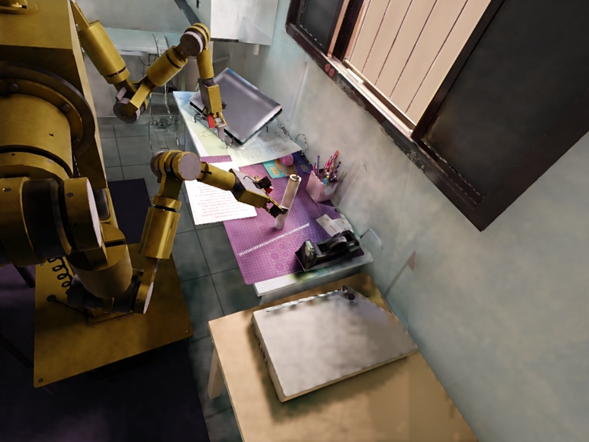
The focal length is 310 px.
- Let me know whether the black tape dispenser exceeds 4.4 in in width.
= nope
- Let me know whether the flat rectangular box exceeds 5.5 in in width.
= yep
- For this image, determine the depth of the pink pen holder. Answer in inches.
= 47.5
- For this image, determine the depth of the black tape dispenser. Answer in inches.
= 40.1
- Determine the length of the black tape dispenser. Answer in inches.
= 8.3
